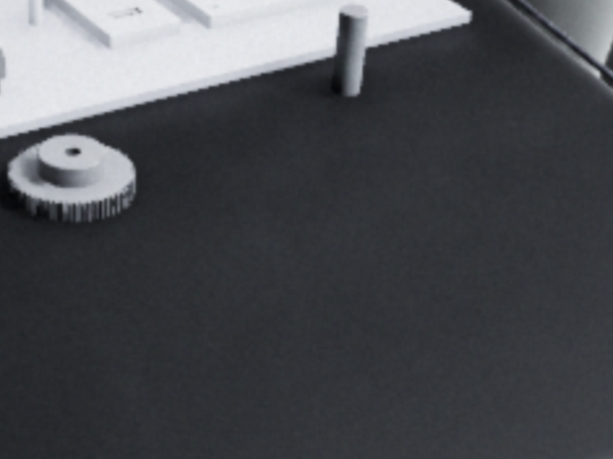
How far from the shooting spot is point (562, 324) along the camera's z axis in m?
0.703

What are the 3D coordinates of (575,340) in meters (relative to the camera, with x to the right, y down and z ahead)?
(0.119, 0.049, 0.694)

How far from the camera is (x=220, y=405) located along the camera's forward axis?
63.3 cm

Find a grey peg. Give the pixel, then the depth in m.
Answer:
(348, 19), 0.848 m

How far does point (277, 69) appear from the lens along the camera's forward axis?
0.893m

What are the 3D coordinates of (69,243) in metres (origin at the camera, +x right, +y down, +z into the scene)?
(-0.110, 0.007, 0.724)

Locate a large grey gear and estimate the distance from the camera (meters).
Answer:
(69,168), 0.741 meters

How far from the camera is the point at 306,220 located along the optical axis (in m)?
0.759

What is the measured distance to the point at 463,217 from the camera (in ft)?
2.538

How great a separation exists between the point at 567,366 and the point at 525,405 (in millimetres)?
36

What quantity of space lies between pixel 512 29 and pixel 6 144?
33.4cm

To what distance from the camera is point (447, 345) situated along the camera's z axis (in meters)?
0.682

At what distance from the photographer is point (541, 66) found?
3.034 feet

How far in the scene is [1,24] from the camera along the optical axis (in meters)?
0.898
